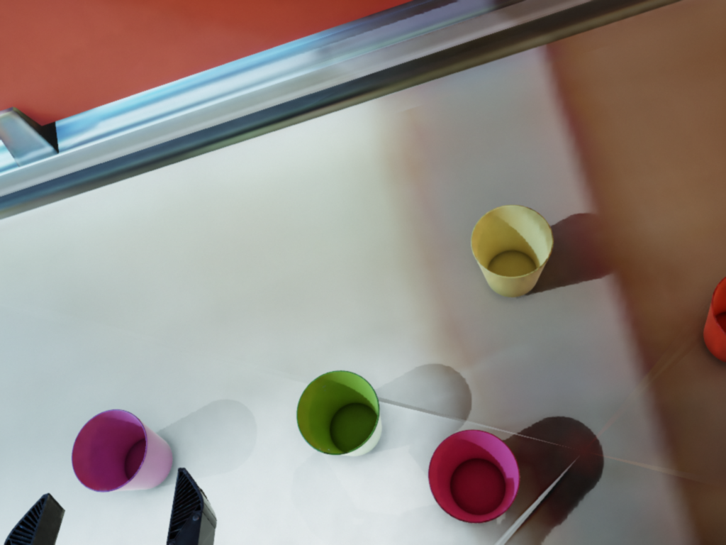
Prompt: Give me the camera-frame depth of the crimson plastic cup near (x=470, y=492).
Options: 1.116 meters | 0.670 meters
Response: 0.670 meters

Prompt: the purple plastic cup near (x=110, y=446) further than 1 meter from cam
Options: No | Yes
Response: No

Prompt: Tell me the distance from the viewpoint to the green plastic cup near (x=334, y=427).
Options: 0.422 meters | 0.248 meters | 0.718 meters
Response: 0.718 meters

